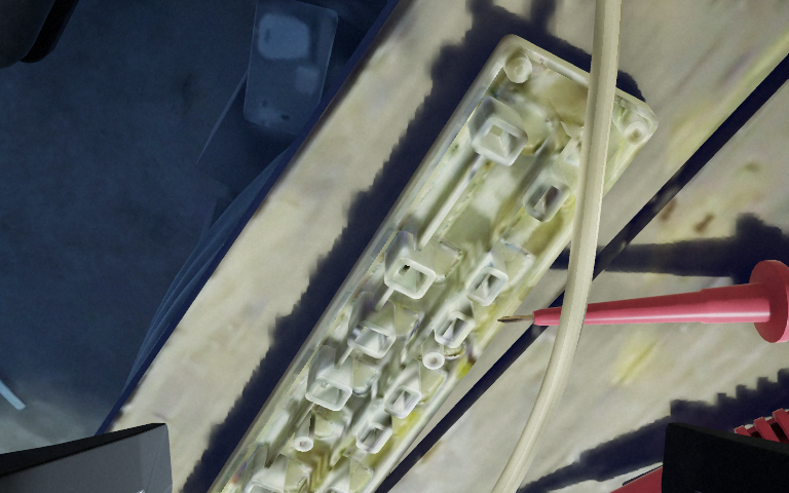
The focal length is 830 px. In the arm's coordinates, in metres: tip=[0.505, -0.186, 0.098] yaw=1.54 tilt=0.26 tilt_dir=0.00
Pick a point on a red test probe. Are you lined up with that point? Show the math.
Red test probe: pixel (769, 313)
Where the gripper would land: (403, 137)
Error right in the picture ≈ 0.129 m
Error up in the picture ≈ -0.058 m
Picture right, in the arm's axes = (cos(yaw), sin(yaw)) = (cos(1.54), sin(1.54)) = (0.031, 1.000)
Picture up, in the arm's axes = (-sin(yaw), cos(yaw)) = (-1.000, 0.031)
Move = error right * picture right + error up * picture up = 0.129 * (0.031, 1.000) + (-0.058) * (-1.000, 0.031) = (0.062, 0.127) m
New position = tip + move = (0.505, -0.186) + (0.062, 0.127) = (0.567, -0.059) m
Length of the move = sqrt(0.062^2 + 0.127^2) = 0.141 m
Lined up (within 0.02 m)? 0.141 >= 0.02, so no
